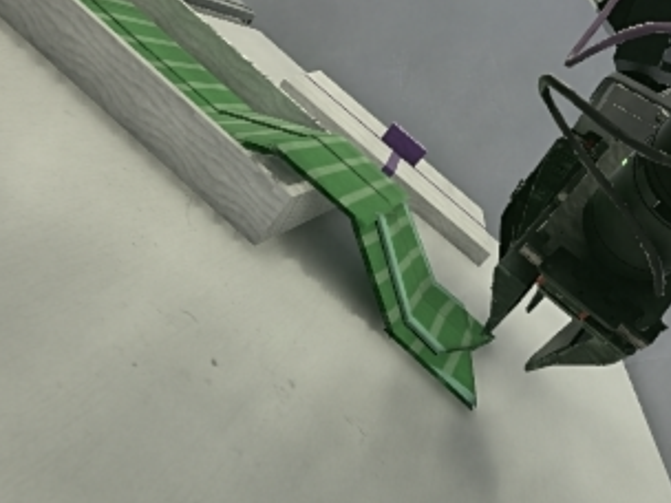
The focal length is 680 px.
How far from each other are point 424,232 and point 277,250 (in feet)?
1.146

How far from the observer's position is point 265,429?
10.84 inches

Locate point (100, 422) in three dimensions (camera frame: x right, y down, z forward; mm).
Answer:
(-79, 57, 216)

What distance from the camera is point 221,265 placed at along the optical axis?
36.8 cm

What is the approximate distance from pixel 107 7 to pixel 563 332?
0.420 metres

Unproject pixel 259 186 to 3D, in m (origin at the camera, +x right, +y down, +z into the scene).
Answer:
(-0.046, -0.036, 0.410)

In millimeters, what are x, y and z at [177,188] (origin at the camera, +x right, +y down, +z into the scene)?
(-95, -35, 410)

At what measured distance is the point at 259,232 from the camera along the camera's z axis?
415mm

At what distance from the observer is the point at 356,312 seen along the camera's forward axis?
0.445 m

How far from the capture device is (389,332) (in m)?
0.445

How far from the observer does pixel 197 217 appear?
397mm

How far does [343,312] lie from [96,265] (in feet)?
0.594

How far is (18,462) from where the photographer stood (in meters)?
0.183

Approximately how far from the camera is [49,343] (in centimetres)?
23.1

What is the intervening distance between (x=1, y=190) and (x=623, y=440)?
0.585 m

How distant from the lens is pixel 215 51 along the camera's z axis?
0.626 meters

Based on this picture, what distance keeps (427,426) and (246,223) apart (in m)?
0.161
